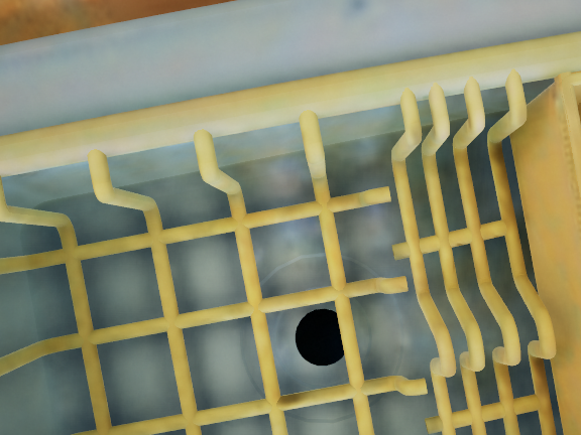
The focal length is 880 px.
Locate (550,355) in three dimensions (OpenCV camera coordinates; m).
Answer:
(0.062, 0.033, 0.208)

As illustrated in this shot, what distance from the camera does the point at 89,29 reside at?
208 mm

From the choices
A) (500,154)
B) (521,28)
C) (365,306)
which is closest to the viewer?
(521,28)

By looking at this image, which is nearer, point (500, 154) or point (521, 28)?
point (521, 28)

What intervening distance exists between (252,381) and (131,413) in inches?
1.46

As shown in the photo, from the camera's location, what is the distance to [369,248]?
257 millimetres

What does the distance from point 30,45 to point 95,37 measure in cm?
1.5

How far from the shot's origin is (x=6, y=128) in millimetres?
208

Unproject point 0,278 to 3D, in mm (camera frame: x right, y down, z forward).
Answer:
(-79, 17, 241)

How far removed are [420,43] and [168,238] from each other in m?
0.092

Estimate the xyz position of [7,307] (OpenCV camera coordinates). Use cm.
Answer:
(-7.7, 2.5, 24.2)

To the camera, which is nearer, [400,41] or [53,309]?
[400,41]

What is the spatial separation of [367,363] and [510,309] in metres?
0.044

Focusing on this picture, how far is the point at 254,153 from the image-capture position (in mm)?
244

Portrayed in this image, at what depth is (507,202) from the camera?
234mm

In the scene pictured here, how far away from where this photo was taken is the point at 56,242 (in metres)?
0.261

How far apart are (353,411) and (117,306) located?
0.076 metres

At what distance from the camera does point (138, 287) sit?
0.854ft

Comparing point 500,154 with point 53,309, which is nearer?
point 500,154

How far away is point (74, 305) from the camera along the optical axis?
0.252 metres

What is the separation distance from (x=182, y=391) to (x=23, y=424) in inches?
1.71

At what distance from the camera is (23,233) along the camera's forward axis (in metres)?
0.259

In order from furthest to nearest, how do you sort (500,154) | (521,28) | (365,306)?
(365,306)
(500,154)
(521,28)
